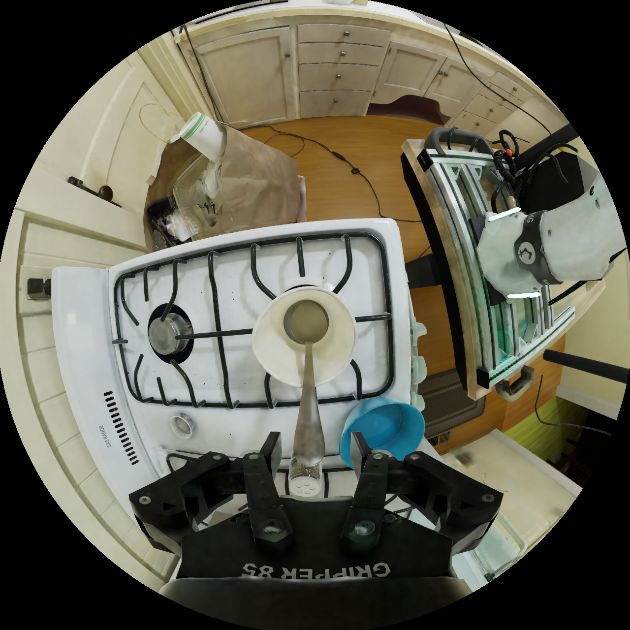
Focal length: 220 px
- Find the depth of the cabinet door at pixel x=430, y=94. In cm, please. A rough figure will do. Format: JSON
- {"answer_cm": 81}
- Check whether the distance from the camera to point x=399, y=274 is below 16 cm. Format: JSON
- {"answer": false}
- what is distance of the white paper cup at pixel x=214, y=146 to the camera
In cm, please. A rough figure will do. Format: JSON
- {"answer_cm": 30}
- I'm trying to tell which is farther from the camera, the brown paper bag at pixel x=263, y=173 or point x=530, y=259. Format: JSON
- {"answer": "brown paper bag at pixel x=263, y=173"}
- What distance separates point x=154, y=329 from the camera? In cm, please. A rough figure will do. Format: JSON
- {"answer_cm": 29}
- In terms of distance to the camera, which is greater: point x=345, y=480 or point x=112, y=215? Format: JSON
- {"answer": "point x=112, y=215"}
